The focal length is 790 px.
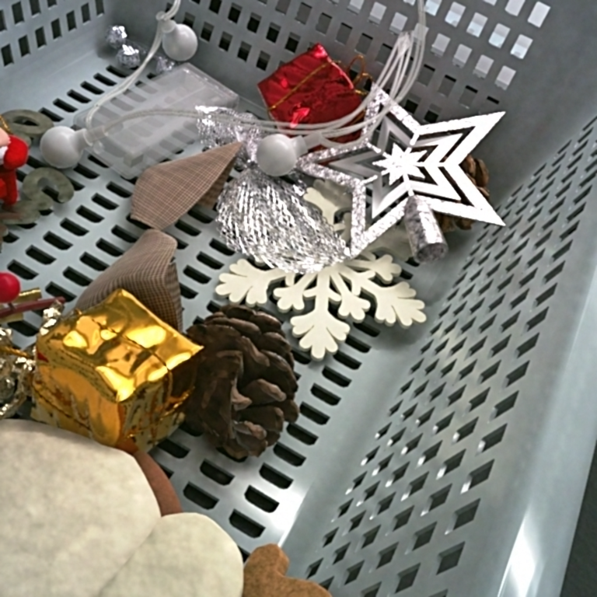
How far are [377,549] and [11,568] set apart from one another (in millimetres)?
82

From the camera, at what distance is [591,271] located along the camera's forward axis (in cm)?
18.9

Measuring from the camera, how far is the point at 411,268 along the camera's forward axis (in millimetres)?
330

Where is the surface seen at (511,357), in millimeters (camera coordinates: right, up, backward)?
(52, -14, -193)

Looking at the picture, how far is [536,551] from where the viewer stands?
0.132 m

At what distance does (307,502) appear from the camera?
244 mm

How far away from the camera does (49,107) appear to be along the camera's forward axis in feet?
1.107

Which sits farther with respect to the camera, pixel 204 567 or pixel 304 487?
pixel 304 487

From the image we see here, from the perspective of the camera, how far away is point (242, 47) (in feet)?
1.448

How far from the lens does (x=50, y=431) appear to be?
216 mm

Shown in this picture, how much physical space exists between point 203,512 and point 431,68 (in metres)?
0.323

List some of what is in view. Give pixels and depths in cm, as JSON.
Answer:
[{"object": "grey-gold lettering ornament", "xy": [15, 216], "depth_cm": 28.6}, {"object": "brown pine cone", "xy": [256, 397], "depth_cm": 22.7}, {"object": "gold gift box ornament", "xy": [109, 386], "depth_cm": 20.7}, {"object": "silver star ornament", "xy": [433, 242], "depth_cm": 29.0}, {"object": "white snowflake ornament", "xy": [242, 278], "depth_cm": 29.4}]

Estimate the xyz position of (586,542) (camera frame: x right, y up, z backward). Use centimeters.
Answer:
(9.6, -8.2, -26.6)

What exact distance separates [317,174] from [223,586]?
191mm

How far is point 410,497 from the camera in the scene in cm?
18.6

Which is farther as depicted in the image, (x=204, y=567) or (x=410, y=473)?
(x=410, y=473)

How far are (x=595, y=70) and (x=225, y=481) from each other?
0.216 metres

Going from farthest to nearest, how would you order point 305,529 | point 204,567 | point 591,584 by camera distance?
1. point 591,584
2. point 305,529
3. point 204,567
